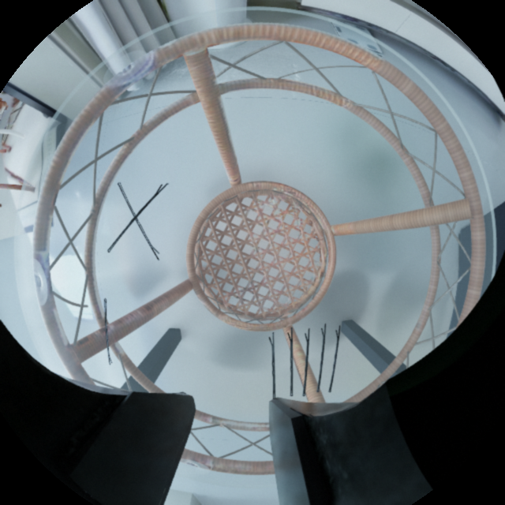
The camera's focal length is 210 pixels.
Which of pixel (x=272, y=364) and pixel (x=144, y=234) is closer to the fingertips?
pixel (x=272, y=364)
Do you know how far the fingertips are from pixel (x=127, y=200)? (in m) Digits only.
0.120
